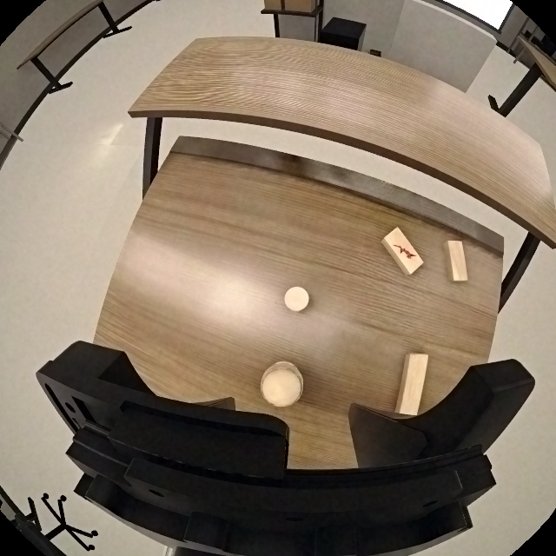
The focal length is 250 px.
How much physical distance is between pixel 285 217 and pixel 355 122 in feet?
0.541

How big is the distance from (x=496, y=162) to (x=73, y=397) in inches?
15.74

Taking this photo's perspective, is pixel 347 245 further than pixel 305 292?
Yes

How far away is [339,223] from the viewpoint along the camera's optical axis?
34.0cm

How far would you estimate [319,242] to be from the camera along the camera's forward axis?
337mm

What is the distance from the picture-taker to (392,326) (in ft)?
1.021

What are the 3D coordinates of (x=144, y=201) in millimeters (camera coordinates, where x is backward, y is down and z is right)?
(-368, -130, -226)

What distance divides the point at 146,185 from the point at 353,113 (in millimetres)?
348

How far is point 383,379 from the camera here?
0.299 m

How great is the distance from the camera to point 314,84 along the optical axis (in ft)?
0.767

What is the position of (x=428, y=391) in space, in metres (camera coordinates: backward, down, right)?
(-0.290, 0.164, 0.218)

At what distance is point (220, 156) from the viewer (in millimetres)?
372

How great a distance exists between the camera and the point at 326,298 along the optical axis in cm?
32.3

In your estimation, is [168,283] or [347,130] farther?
[168,283]

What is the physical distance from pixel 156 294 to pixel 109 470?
0.346 metres

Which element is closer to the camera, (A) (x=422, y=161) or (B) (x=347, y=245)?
(A) (x=422, y=161)

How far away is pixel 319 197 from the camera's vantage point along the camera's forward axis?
34.9 cm
